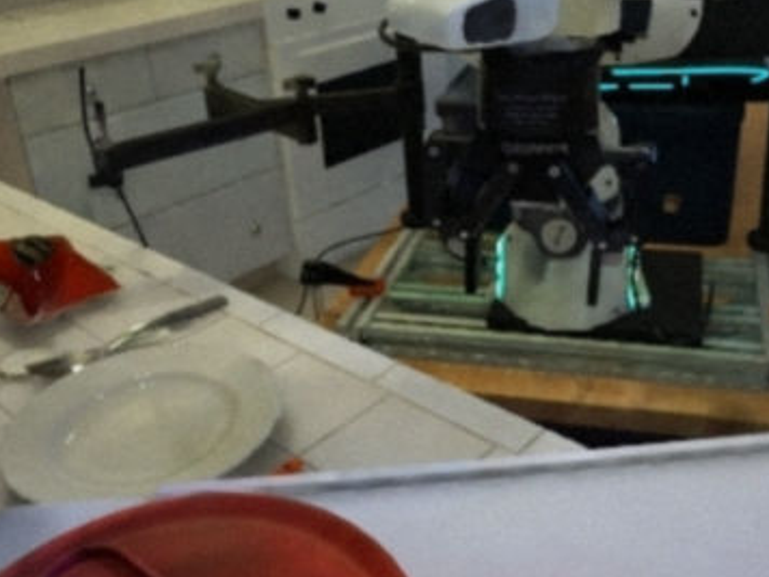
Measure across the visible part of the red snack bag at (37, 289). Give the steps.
Physical span ≈ 8.7 cm
Edge pixels: (31, 235), (41, 321)
Span in the image = √((41 - 31)² + (321 - 235)²) = 87 px
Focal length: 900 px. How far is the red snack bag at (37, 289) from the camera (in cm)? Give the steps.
Distance from the camera = focal length × physical span / span in the image = 900 × 8.7 / 87 = 90.0 cm
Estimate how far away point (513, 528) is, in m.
0.318
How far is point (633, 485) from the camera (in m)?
0.335
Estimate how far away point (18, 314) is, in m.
0.845
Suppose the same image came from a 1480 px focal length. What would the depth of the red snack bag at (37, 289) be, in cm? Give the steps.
Distance from the camera = focal length × physical span / span in the image = 1480 × 8.7 / 87 = 148.0 cm
